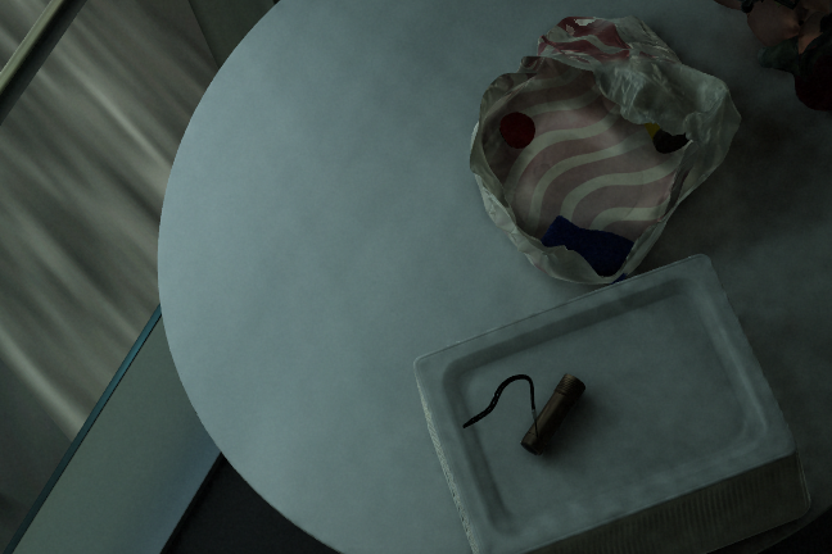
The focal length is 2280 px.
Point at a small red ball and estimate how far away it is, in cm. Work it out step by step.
Position in the image: (512, 126)
Edge pixels: (509, 113), (526, 146)
Span in the image = √((526 - 509)² + (146 - 113)²) = 37 px
Actual span ≈ 4.5 cm
Distance from the camera = focal length × actual span / span in the image = 2280 × 4.5 / 37 = 277.3 cm
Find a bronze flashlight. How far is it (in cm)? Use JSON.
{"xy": [548, 426], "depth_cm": 243.2}
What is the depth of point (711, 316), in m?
2.492
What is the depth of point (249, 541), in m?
3.413
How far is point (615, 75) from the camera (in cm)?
267.5
